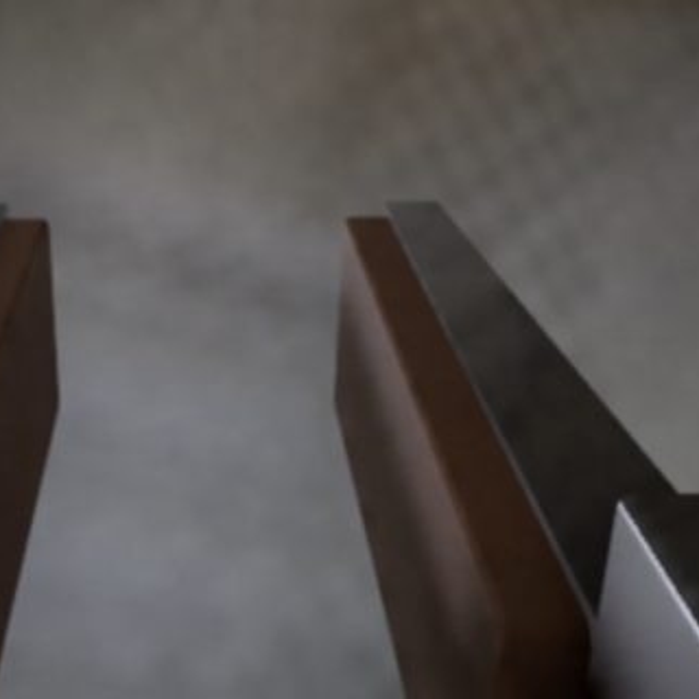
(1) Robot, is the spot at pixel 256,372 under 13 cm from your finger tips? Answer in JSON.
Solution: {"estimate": true}
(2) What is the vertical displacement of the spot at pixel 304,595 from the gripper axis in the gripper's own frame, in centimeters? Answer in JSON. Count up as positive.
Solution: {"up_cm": -7.5}
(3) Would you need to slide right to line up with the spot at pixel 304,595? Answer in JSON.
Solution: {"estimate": true}
